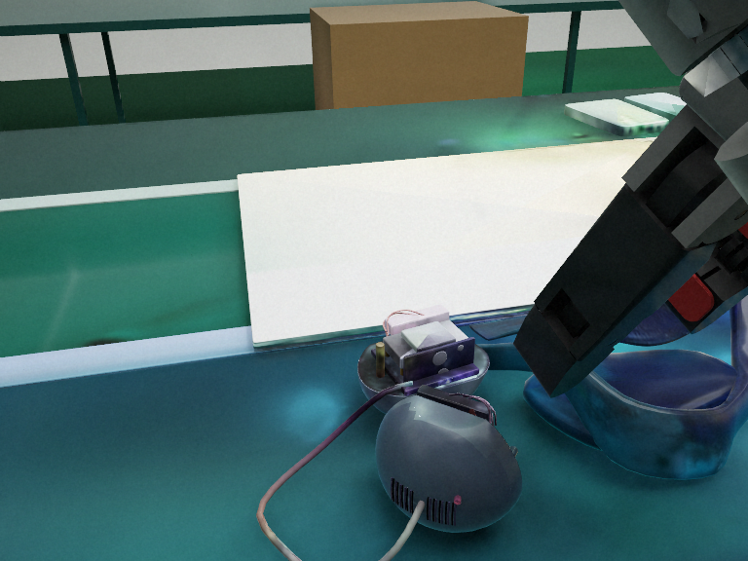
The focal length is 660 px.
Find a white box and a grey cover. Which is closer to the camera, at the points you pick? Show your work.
White box: at (604, 111), depth: about 126.0 cm
Grey cover: at (414, 463), depth: about 38.6 cm
Comparison: 38.6 < 126.0
Closer: grey cover
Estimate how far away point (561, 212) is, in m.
0.84
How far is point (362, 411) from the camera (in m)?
0.46
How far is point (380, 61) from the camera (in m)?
2.01
